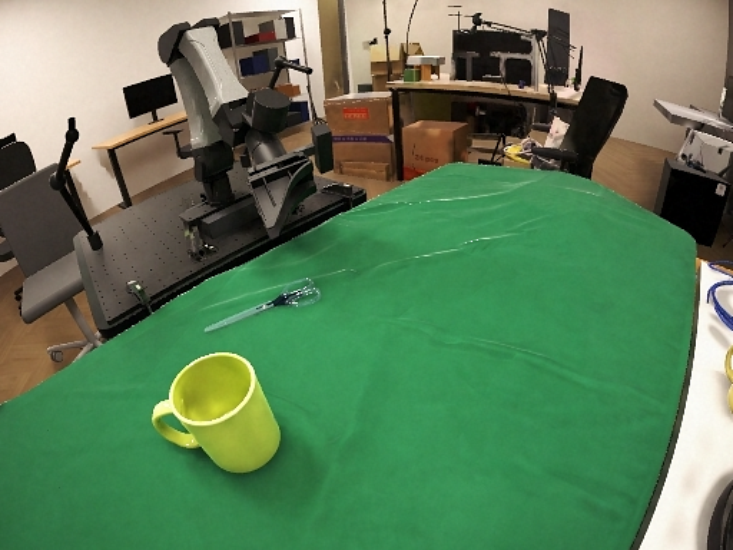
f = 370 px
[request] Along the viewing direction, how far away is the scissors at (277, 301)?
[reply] 21.5 inches.
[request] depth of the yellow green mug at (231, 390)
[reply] 14.4 inches.
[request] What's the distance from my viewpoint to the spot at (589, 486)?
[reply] 10.6 inches.
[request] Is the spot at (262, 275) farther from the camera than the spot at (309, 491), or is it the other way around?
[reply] The spot at (262, 275).
